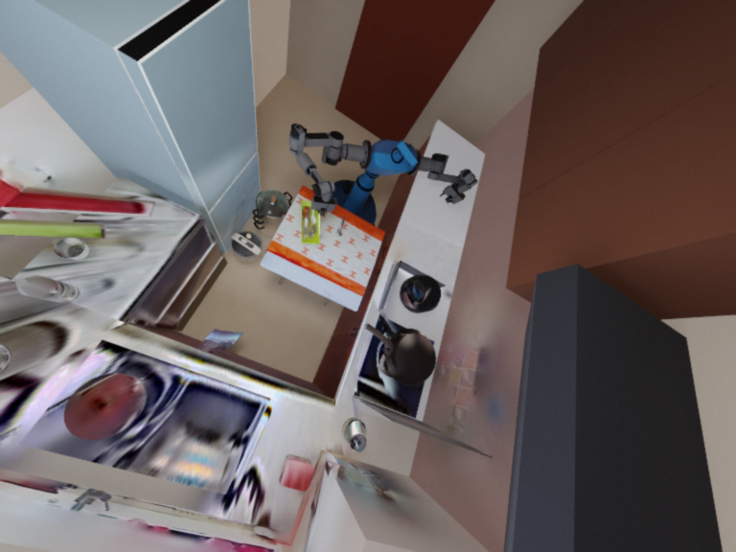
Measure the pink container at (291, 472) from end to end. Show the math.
Actual size ≈ 15.5 cm
Endpoints: (280, 467), (312, 478)
Apparent size = √((312 − 280)² + (478 − 467)²) = 34 px
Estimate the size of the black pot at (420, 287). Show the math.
Actual size ≈ 25.9 cm
Endpoints: (399, 293), (440, 293)
Apparent size = 440 − 399 = 41 px
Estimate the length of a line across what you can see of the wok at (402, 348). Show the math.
Actual size ≈ 26.1 cm
Endpoints: (386, 358), (425, 335)
Apparent size = √((425 − 386)² + (358 − 335)²) = 45 px
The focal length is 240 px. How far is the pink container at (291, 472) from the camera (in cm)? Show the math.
Depth = focal length × actual size / apparent size = 240 × 15.5 / 34 = 109.4 cm
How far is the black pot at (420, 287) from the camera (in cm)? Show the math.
Depth = focal length × actual size / apparent size = 240 × 25.9 / 41 = 151.6 cm
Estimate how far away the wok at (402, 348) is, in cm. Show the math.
Depth = focal length × actual size / apparent size = 240 × 26.1 / 45 = 139.2 cm
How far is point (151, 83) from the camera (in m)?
0.737
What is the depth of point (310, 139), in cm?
131.0
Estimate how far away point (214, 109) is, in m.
1.053
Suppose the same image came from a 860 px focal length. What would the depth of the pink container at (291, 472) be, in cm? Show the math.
Depth = focal length × actual size / apparent size = 860 × 15.5 / 34 = 392.1 cm
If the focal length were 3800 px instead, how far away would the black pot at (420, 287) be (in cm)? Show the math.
Depth = focal length × actual size / apparent size = 3800 × 25.9 / 41 = 2400.5 cm
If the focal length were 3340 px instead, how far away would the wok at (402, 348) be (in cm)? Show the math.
Depth = focal length × actual size / apparent size = 3340 × 26.1 / 45 = 1937.2 cm
